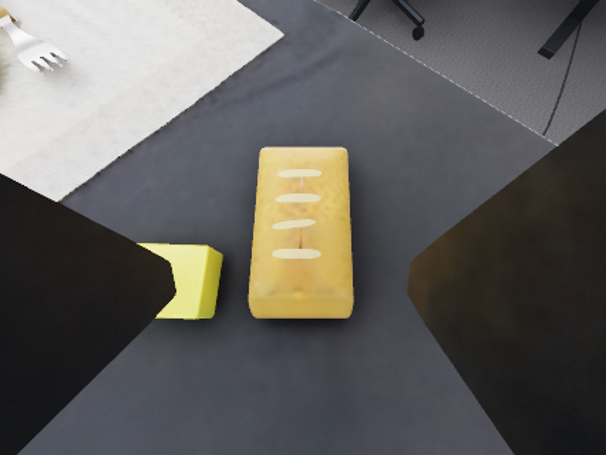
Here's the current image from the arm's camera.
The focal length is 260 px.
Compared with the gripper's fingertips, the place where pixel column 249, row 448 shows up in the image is lower.
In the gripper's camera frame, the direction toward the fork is up.
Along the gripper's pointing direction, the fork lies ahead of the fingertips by 14.8 centimetres.
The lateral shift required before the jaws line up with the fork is 19.9 centimetres to the left.
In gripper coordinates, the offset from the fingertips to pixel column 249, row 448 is 2.3 centimetres to the left, 9.6 centimetres down and 1.0 centimetres forward.
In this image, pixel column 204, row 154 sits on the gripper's left.
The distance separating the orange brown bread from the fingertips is 3.8 centimetres.
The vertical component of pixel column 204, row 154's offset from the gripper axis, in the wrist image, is 3.2 centimetres up.
